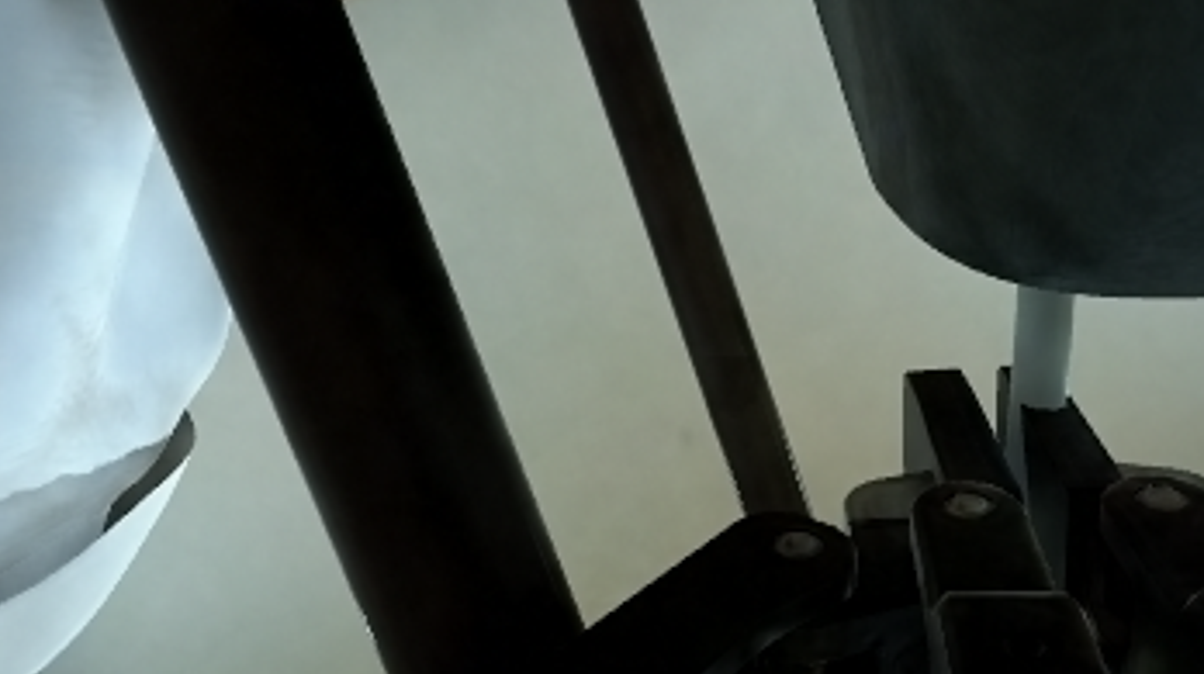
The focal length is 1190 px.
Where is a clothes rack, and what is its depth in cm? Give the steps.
Location: (468, 558)
Endpoints: (221, 288), (420, 204)
Size in the image = √((420 - 221)² + (288 - 204)²) = 216 px
Real size ≈ 1.9 cm
Depth = focal length · real size / size in the image = 1190 · 1.9 / 216 = 10.5 cm
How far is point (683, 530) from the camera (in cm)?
212.2
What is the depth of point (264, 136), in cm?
9.9
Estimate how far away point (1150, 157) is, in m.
0.079
